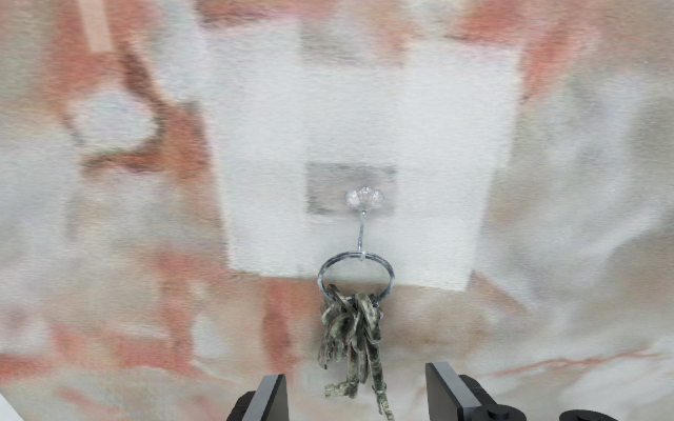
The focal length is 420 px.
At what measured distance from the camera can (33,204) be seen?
0.168 metres

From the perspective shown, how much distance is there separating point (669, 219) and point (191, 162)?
18.6 cm

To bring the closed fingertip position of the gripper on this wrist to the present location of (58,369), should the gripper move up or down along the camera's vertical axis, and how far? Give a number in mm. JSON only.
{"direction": "down", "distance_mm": 26}

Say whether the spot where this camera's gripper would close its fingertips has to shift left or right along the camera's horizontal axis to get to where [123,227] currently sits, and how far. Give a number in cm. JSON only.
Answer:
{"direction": "left", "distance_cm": 9.5}

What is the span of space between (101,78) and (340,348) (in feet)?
0.511

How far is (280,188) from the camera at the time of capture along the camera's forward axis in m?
0.161

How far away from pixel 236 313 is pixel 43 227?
8.9 cm

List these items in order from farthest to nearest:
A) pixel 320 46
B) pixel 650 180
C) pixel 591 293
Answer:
pixel 591 293, pixel 650 180, pixel 320 46

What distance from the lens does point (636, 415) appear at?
25.5cm

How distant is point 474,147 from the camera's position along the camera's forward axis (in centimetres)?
15.0

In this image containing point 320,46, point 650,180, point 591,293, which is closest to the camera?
point 320,46

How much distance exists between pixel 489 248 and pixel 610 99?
0.070 m

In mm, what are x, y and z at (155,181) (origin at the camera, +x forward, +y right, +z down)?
(160, -69, -11)

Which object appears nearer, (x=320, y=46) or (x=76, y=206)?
(x=320, y=46)

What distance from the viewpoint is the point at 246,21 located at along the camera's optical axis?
12.6cm

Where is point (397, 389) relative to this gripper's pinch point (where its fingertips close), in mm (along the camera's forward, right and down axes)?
(101, 28, 39)

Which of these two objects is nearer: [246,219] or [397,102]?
[397,102]

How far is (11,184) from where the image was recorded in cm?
16.2

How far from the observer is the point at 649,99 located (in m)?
0.138

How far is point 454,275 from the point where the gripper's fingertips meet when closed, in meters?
0.073

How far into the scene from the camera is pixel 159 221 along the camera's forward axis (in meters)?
0.172

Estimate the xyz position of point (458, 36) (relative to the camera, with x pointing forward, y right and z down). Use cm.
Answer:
(12.7, 3.7, -5.2)

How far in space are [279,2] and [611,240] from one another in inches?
6.16

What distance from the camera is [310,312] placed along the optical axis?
8.00 inches

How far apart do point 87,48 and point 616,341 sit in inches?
10.23

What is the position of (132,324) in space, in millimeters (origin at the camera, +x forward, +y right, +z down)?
(211, -102, 57)
